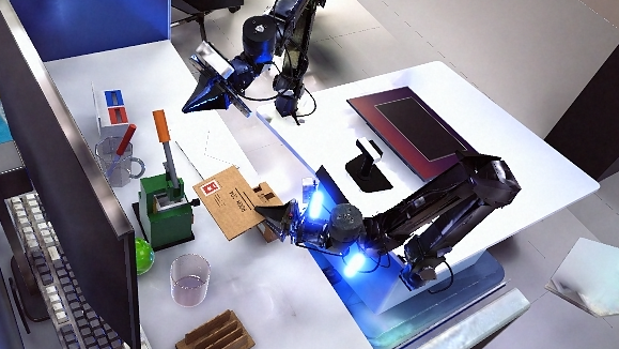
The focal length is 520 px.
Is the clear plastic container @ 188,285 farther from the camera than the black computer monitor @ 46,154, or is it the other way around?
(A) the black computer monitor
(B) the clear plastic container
(B)
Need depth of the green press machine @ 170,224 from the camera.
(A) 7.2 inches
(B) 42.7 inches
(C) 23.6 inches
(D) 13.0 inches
(B)
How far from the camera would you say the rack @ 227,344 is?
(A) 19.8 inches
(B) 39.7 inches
(B)
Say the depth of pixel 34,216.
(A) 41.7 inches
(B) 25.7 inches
(A)
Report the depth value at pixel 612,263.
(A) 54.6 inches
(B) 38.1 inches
(A)
